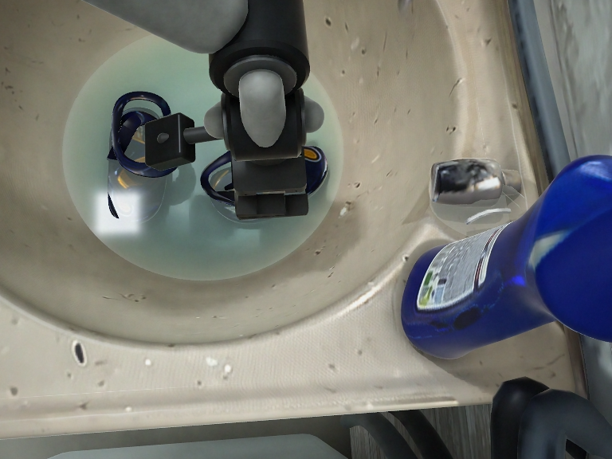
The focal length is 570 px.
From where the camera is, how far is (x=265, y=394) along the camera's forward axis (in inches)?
15.04

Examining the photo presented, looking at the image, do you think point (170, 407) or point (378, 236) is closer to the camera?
point (170, 407)

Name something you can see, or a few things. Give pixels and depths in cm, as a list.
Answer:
- blue bottle (561, 286): 22.3 cm

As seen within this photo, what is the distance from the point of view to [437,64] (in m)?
0.504

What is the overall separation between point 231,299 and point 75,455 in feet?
2.580

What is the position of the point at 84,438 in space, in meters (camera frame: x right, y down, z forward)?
(-0.471, 0.446, 1.206)

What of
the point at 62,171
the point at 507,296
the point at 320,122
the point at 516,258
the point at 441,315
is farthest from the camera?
the point at 62,171

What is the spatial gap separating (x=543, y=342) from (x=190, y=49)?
12.20 inches

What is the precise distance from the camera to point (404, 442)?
23.60 inches

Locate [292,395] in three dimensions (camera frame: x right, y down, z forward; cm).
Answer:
(-0.9, 11.2, 38.1)

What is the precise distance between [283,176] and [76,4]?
0.949 ft

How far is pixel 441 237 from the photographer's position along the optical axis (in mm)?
436

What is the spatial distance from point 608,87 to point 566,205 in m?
0.175

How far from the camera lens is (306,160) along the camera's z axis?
61.2cm

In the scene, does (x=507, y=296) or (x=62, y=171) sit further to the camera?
(x=62, y=171)

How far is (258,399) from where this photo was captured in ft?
1.237

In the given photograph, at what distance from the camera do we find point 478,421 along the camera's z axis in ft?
1.884

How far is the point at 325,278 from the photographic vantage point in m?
0.510
